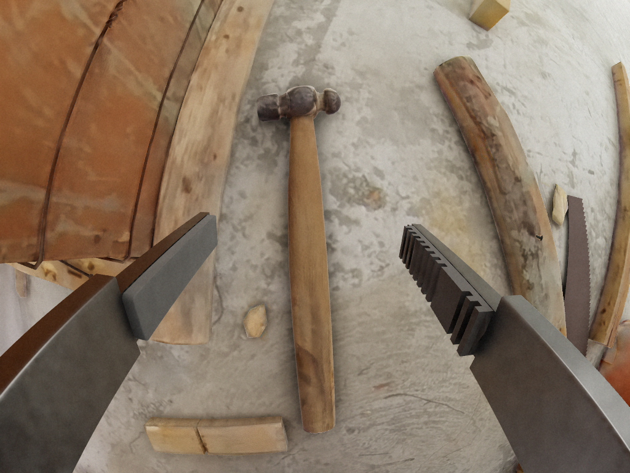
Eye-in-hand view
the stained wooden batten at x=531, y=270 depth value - 23 cm.
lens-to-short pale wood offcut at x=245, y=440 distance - 23 cm.
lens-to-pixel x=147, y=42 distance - 14 cm.
